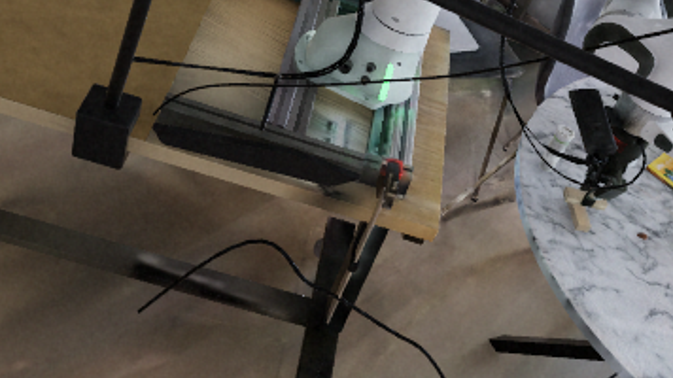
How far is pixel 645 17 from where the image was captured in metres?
1.318

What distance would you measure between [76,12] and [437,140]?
0.670 metres

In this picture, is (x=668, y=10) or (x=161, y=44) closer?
(x=161, y=44)

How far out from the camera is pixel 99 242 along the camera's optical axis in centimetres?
206.1

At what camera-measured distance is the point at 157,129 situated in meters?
1.404

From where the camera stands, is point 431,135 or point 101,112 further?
point 431,135

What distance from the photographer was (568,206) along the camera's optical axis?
5.113 feet

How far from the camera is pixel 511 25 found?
0.935 metres

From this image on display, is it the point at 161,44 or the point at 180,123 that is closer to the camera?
the point at 180,123

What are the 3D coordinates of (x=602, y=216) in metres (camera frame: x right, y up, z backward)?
(0.466, -0.048, -1.567)

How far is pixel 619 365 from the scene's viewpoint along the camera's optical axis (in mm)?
1331

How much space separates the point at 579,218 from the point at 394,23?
1.491 ft

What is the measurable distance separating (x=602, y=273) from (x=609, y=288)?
3.1cm

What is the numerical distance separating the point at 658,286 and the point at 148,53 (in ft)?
3.108

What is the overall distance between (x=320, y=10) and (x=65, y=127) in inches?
22.40

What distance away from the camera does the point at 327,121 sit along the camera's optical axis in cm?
158.2

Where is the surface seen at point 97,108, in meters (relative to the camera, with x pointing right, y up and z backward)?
(-0.361, 0.122, -1.394)

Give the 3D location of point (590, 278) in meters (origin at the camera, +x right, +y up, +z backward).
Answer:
(0.410, -0.145, -1.444)

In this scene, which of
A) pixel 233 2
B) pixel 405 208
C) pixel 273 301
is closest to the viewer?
pixel 405 208

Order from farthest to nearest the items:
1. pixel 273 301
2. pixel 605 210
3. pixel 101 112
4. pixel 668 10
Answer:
pixel 668 10 → pixel 273 301 → pixel 605 210 → pixel 101 112

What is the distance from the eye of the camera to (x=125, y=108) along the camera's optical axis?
1411 millimetres

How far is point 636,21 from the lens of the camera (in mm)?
1309

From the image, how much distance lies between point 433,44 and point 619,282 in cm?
65.7
